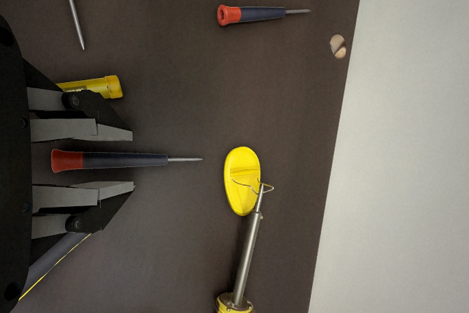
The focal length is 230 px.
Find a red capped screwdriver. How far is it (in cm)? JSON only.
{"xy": [239, 16], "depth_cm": 21.2}
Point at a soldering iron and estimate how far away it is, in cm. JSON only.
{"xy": [231, 304], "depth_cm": 20.4}
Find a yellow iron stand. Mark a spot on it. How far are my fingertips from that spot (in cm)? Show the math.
Where the fingertips would meet: at (113, 161), depth ≈ 15.6 cm
Yellow iron stand: at (239, 186), depth ≈ 22.4 cm
Ahead = object depth - fingertip depth = 22.4 - 15.6 = 6.8 cm
Right of the fingertips ≈ 9.0 cm
Down from the fingertips ≈ 2.4 cm
Straight-line distance = √(ahead² + right² + down²) = √(6.8² + 9.0² + 2.4²) = 11.5 cm
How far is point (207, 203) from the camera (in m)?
0.215
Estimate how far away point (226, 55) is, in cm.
22.1
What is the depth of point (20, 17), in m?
0.156
